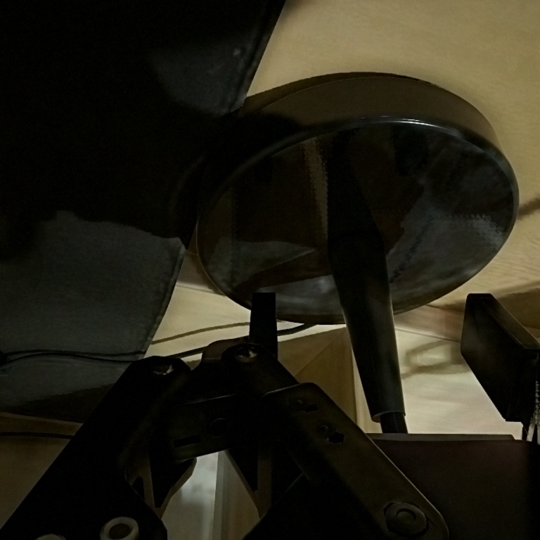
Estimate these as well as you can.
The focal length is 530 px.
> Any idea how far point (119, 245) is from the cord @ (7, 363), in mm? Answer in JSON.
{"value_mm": 123}
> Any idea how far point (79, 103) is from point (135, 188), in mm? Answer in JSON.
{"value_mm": 39}
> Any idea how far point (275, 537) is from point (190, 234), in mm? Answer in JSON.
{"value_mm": 155}
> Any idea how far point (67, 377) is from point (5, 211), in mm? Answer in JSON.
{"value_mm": 150}
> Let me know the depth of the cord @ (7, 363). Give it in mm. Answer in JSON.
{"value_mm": 287}
